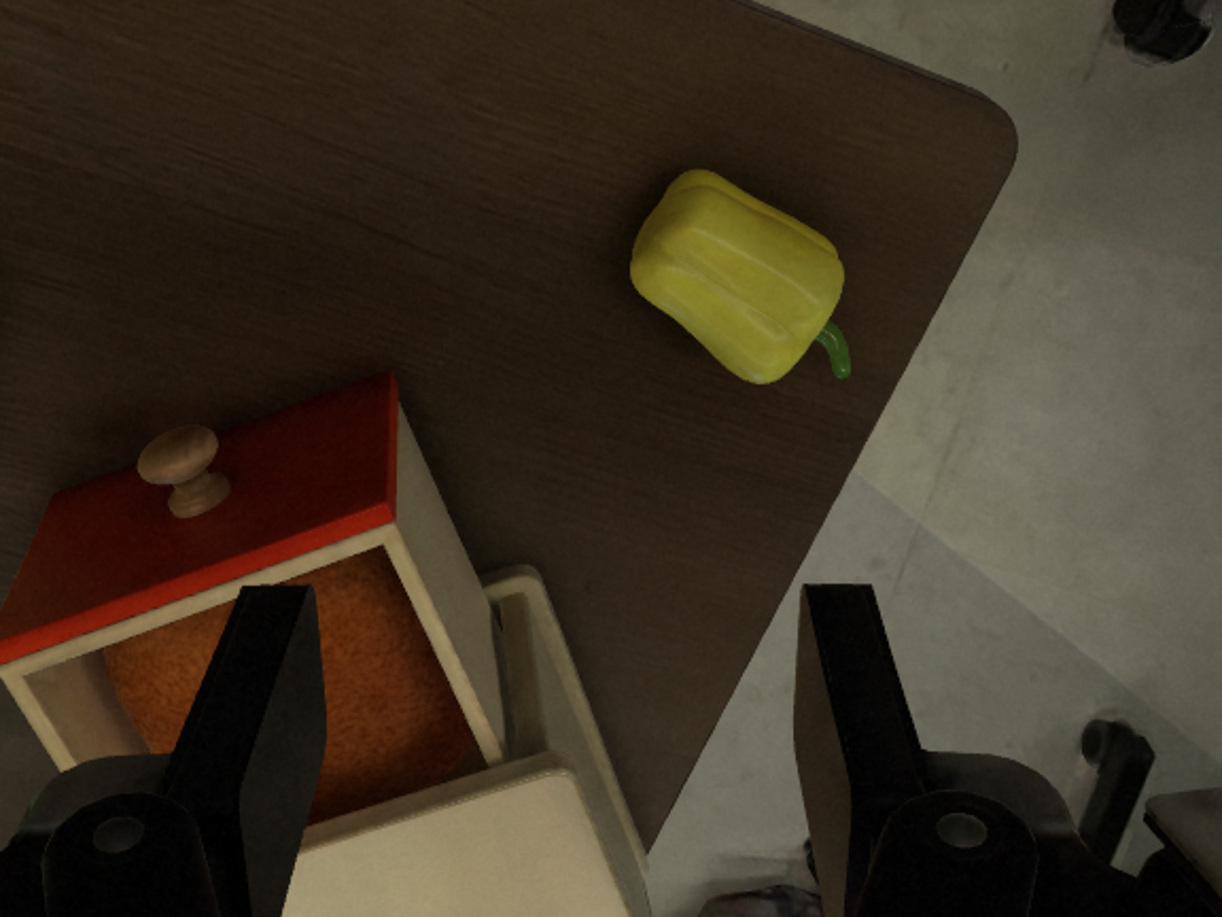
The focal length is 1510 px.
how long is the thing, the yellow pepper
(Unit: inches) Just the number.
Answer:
2.9
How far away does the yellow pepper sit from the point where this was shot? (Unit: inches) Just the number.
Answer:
16.9
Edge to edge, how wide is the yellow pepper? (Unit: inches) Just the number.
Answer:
1.8
